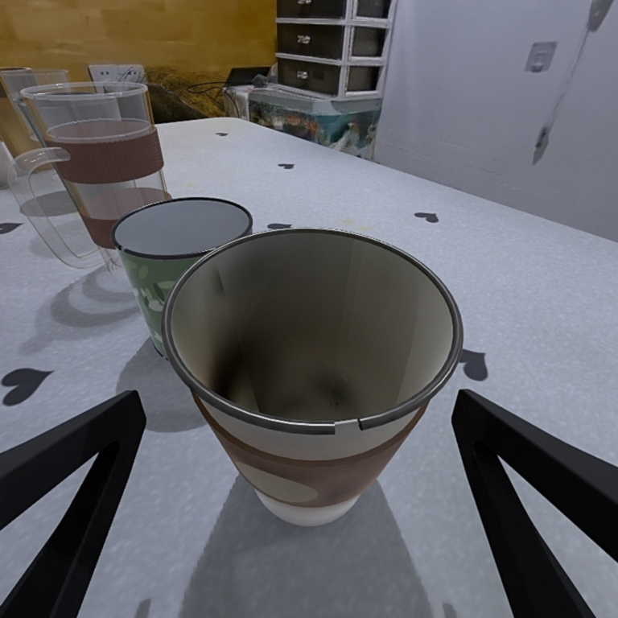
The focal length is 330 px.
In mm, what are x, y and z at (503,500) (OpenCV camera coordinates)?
(50, 49, 85)

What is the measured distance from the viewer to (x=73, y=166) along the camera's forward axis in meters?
0.211

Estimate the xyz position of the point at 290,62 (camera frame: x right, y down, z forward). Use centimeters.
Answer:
(-6.3, -82.0, 110.5)

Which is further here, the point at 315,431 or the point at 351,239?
the point at 351,239

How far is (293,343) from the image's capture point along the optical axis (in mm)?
156

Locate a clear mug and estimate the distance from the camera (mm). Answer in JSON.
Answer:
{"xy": [96, 121], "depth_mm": 197}

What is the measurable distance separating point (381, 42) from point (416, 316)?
122.9 centimetres

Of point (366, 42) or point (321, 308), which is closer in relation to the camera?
point (321, 308)

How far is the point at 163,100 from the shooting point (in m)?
1.015

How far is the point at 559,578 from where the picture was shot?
0.247 feet

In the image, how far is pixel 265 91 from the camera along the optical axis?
114.3 cm

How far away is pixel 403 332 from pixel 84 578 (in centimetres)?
11.3

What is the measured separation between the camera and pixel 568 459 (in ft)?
0.209

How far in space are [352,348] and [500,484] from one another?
0.074 metres

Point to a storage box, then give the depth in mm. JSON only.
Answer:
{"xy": [288, 98], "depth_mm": 1041}

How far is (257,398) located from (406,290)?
0.286ft

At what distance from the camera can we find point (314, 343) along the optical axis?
0.157 metres

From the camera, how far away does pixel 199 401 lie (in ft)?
0.298

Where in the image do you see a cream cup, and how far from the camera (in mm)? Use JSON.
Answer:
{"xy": [315, 339], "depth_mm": 155}

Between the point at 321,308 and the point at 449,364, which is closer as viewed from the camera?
the point at 449,364
